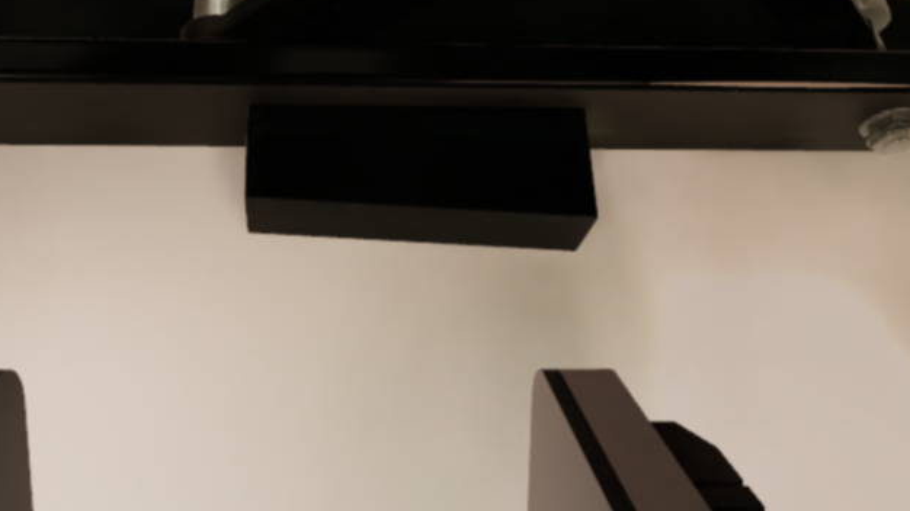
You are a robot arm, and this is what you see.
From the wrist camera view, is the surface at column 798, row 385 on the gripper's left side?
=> No.
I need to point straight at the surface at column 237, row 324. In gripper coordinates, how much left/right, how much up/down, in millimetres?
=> Left by 33 millimetres; down by 64 millimetres.
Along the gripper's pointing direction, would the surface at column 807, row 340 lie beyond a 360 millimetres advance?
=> No.
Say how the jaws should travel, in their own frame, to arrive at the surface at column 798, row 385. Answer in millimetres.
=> Right by 153 millimetres; down by 85 millimetres; forward by 216 millimetres.
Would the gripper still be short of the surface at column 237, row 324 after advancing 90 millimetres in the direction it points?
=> Yes.
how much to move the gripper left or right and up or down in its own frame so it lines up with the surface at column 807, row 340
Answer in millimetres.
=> Right by 159 millimetres; down by 73 millimetres.
